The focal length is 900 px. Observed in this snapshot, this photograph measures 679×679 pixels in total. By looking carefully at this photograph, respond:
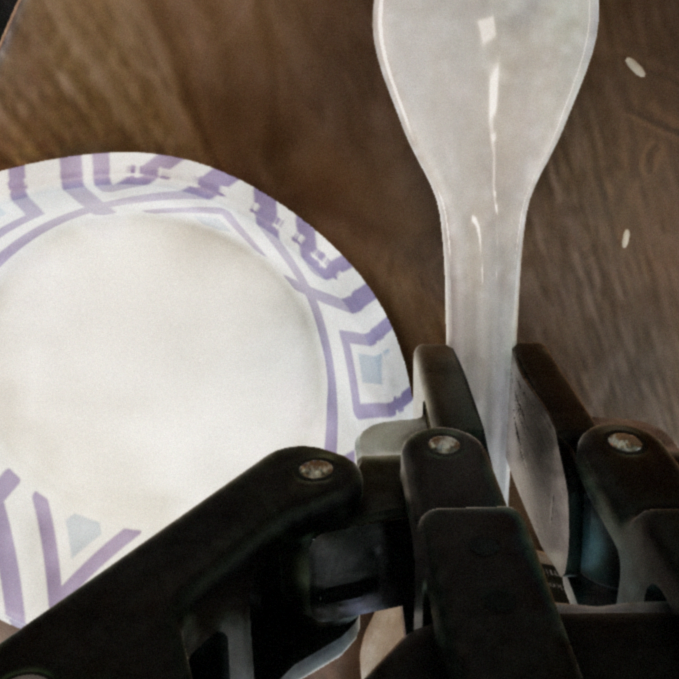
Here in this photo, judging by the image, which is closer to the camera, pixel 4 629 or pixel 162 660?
pixel 162 660

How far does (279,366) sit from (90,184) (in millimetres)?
84

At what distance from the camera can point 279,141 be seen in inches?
9.43

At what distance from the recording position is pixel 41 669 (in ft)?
0.278

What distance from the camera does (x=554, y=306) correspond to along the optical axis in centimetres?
26.3

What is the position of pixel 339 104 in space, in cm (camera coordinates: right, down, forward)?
(0.0, -6.1, 23.6)

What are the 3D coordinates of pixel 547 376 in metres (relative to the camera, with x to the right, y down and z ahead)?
(0.035, 0.006, 0.151)

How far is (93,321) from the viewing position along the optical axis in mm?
258

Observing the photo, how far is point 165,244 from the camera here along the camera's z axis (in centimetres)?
24.9

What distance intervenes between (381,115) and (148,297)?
0.082 m

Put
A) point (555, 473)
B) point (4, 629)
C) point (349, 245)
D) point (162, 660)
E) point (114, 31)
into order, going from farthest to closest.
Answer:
point (4, 629) > point (349, 245) > point (114, 31) > point (555, 473) > point (162, 660)

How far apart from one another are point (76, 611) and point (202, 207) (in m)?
0.141

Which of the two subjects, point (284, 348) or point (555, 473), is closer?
point (555, 473)

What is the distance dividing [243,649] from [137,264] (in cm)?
16.3

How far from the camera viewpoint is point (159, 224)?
0.808 ft

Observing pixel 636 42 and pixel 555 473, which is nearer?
pixel 555 473

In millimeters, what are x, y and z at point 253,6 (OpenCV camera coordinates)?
(-21, -83, 225)

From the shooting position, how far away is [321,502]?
113 mm

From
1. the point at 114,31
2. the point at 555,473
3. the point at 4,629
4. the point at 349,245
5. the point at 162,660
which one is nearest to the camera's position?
the point at 162,660

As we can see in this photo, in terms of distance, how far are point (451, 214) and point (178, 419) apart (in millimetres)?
142

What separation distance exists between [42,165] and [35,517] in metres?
0.118

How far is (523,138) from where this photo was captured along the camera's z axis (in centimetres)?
15.7

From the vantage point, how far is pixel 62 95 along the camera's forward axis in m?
0.232
